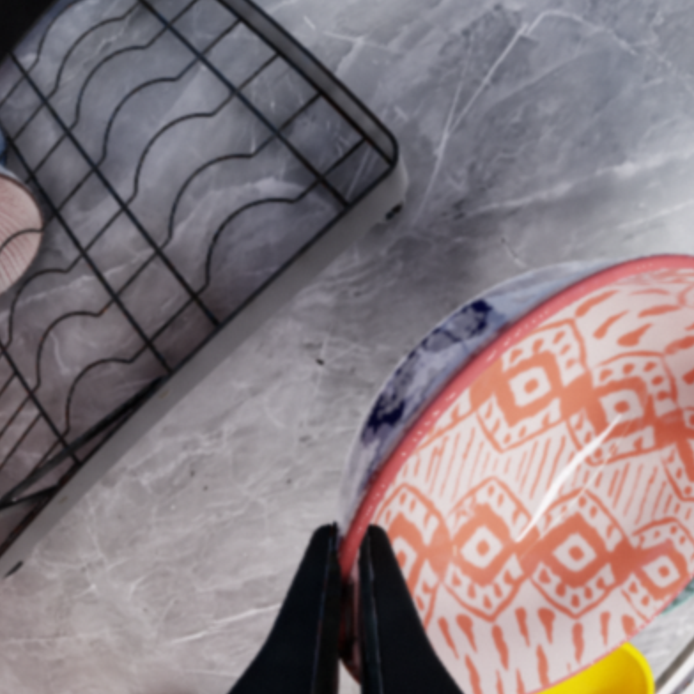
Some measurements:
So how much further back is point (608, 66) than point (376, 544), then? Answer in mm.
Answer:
170 mm
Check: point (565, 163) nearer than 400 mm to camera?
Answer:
yes
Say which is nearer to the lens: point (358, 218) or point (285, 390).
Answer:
point (358, 218)
